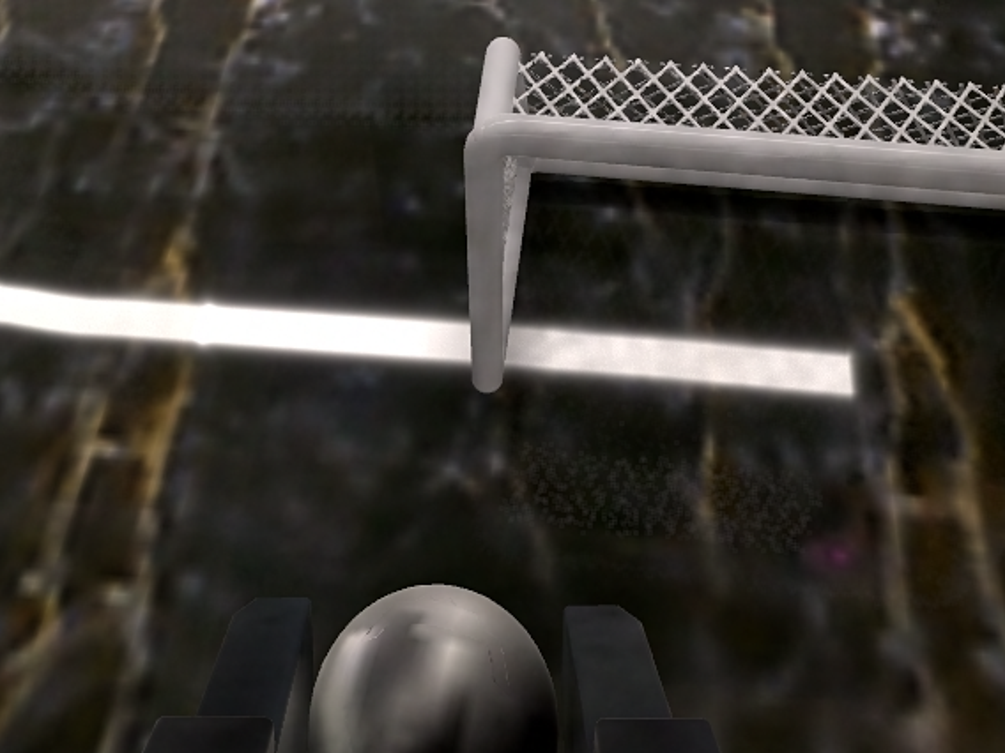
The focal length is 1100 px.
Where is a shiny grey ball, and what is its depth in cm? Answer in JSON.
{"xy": [409, 695], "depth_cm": 11.6}
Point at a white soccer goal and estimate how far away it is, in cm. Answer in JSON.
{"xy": [945, 177], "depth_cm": 14.5}
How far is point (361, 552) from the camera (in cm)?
19.3
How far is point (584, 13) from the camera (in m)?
0.264
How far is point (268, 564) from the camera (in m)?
0.193
